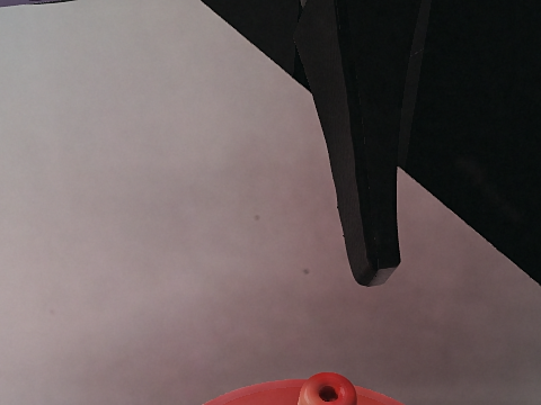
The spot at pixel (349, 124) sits 374 mm from the camera.
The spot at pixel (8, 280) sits 479 mm from the camera.
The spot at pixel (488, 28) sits 937 mm from the camera.
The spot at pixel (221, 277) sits 483 mm from the camera.
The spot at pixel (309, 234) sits 493 mm from the camera.
